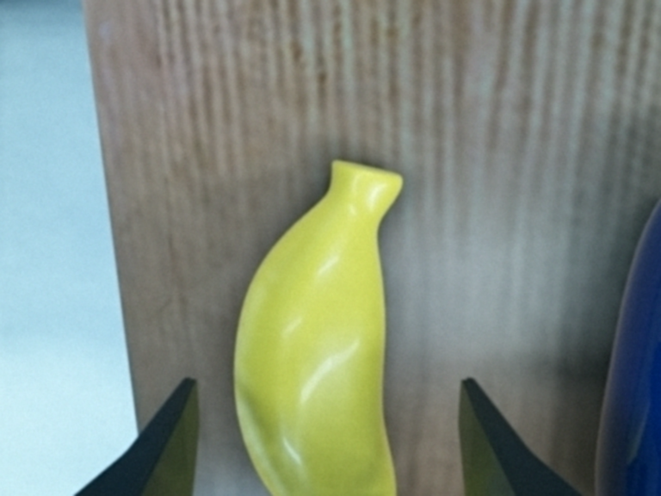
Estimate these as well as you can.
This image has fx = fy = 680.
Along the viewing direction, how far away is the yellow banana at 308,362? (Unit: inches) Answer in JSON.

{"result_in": 5.5}

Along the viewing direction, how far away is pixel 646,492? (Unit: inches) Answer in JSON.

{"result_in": 5.7}

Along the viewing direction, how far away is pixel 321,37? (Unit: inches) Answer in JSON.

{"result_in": 6.0}

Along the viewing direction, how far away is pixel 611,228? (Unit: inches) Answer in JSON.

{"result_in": 6.4}

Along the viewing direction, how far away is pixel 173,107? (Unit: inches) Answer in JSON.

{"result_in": 6.2}

